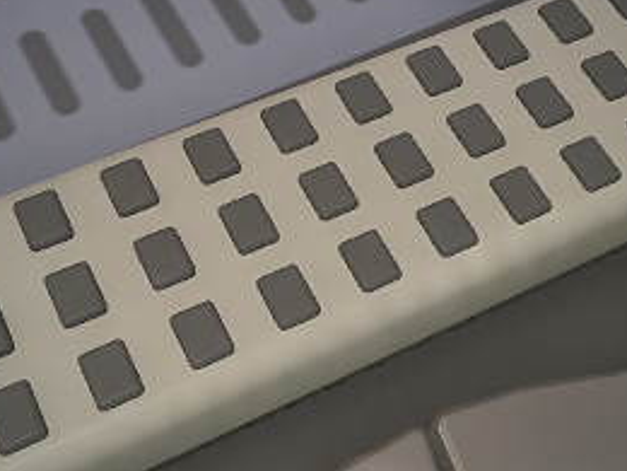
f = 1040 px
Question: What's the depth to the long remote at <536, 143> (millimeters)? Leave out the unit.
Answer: 148

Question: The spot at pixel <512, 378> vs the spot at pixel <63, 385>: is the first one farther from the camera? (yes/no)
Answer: yes

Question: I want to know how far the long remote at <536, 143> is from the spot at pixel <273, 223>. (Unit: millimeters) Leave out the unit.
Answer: 40

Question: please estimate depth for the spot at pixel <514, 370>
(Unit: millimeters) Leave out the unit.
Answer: 151

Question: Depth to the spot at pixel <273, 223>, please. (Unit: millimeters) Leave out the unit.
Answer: 139

